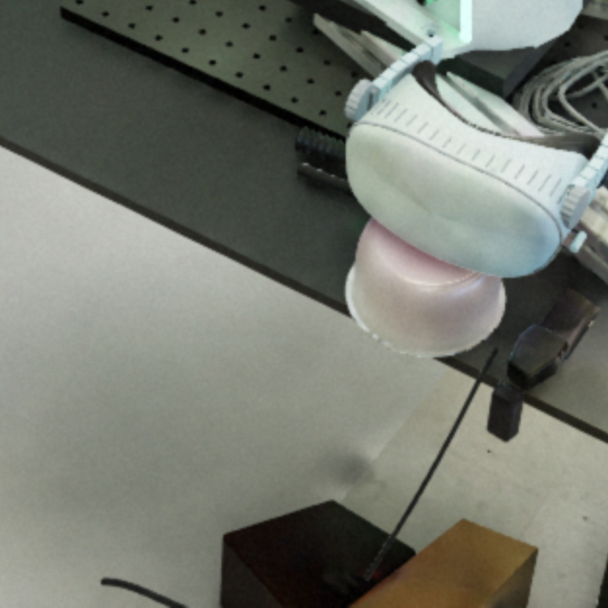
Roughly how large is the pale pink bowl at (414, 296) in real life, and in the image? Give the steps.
Physical size ≈ 11.2 cm
Opposite edges: (351, 269), (489, 333)
Size in pixels = √((489 - 351)² + (333 - 269)²) = 152 px
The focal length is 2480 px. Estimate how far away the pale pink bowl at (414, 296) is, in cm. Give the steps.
Distance from the camera = focal length × physical size / size in pixels = 2480 × 11.2 / 152 = 182.7 cm
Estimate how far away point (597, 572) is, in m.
2.533
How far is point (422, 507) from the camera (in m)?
2.570
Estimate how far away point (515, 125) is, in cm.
189.9
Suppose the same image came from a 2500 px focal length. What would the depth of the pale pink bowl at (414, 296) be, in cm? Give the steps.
Distance from the camera = focal length × physical size / size in pixels = 2500 × 11.2 / 152 = 184.2 cm
